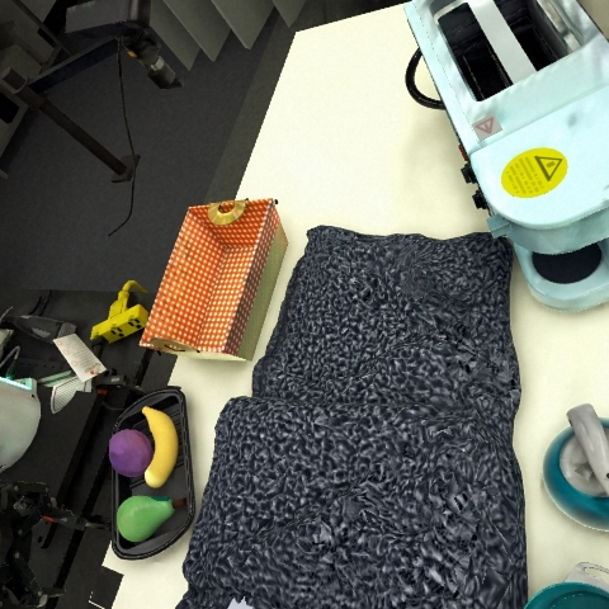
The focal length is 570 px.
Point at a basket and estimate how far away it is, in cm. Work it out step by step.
Location: (209, 263)
Edge pixels: (193, 357), (242, 199)
Size in pixels = √((242 − 193)² + (357 − 199)²) = 165 px
True size ≈ 27.1 cm
Distance from the camera = focal length × true size / size in pixels = 570 × 27.1 / 165 = 93.6 cm
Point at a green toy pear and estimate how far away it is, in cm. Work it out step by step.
Location: (140, 510)
Edge pixels: (151, 496), (151, 535)
Size in pixels = 535 − 496 = 39 px
True size ≈ 5.3 cm
Distance from the camera = focal length × true size / size in pixels = 570 × 5.3 / 39 = 77.5 cm
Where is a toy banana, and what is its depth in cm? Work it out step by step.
Location: (168, 432)
Edge pixels: (159, 411), (162, 484)
Size in pixels = √((162 − 159)² + (484 − 411)²) = 73 px
True size ≈ 11.6 cm
Distance from the camera = focal length × true size / size in pixels = 570 × 11.6 / 73 = 90.6 cm
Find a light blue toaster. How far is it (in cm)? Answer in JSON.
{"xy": [579, 113], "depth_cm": 58.0}
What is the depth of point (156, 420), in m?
0.894
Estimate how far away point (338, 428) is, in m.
0.699
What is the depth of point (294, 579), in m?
0.632
